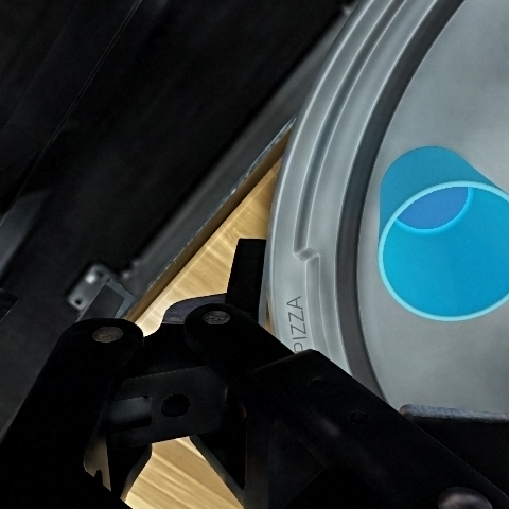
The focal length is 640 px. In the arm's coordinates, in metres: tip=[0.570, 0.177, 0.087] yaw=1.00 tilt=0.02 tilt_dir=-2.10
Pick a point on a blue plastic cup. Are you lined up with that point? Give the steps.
Blue plastic cup: pixel (483, 244)
Going straight down, the gripper lands at: (397, 194)
Offset right in the picture ≈ 0.025 m
Offset up in the picture ≈ -0.007 m
Picture right, in the arm's axes = (cos(yaw), sin(yaw)) = (cos(1.00), sin(1.00)) = (0.540, 0.841)
Picture up, in the arm's axes = (-sin(yaw), cos(yaw)) = (-0.841, 0.540)
Move = offset right × picture right + offset up × picture up = 0.025 × (0.540, 0.841) + (-0.007) × (-0.841, 0.540) = (0.019, 0.017) m
New position = tip + move = (0.570, 0.177) + (0.019, 0.017) = (0.589, 0.194) m
Length of the move = √(0.019² + 0.017²) = 0.025 m
Lined up (within 0.02 m)? 0.025 ≥ 0.02, so no
